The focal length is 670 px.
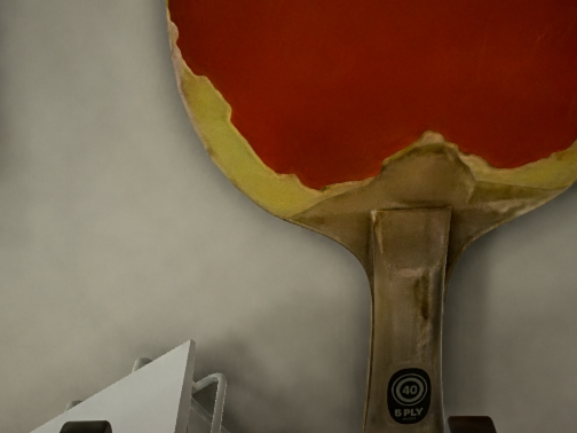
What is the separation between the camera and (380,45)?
7.94 inches

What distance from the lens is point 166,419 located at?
19.6 centimetres

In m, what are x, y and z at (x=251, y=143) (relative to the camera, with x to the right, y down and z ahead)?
(-0.012, -0.023, 0.214)

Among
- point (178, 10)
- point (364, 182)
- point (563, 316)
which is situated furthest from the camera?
point (563, 316)

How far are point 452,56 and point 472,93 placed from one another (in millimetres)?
14

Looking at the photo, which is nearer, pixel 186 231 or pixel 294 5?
pixel 294 5

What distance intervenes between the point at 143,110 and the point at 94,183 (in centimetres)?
3.3

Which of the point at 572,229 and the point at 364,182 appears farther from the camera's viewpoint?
the point at 572,229

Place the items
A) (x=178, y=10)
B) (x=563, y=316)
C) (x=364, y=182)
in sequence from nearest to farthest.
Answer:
(x=178, y=10) < (x=364, y=182) < (x=563, y=316)

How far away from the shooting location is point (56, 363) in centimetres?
26.9

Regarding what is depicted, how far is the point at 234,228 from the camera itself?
0.797ft

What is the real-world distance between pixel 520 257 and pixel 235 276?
10.7 centimetres

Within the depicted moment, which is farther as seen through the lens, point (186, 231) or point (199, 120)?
point (186, 231)

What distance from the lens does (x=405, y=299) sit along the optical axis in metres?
0.232

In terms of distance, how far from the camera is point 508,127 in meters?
0.214

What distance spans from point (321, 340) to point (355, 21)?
5.02 inches

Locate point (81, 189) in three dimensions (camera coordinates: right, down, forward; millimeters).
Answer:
(-71, -9, 235)

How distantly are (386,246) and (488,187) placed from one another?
4.0 cm

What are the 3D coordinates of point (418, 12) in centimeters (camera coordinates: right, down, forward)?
(3.8, -6.1, 19.8)

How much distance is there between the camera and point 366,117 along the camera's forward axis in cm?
21.1

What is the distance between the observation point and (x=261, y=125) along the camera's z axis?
211 mm

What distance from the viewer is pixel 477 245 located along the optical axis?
9.79 inches

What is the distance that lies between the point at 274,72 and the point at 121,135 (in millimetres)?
58
